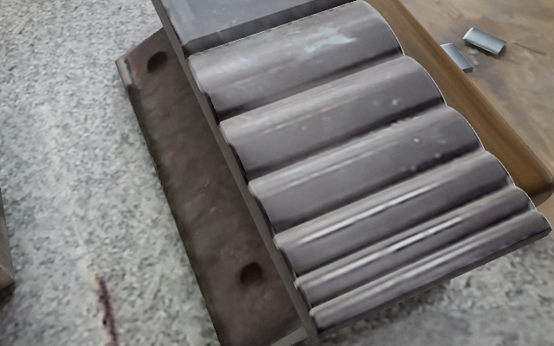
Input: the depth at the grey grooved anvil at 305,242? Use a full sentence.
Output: The photo places the grey grooved anvil at 305,242 at a depth of 121 mm.
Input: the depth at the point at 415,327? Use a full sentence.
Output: The photo places the point at 415,327 at a depth of 225 mm.
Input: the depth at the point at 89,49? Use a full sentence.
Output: The photo places the point at 89,49 at a depth of 322 mm.
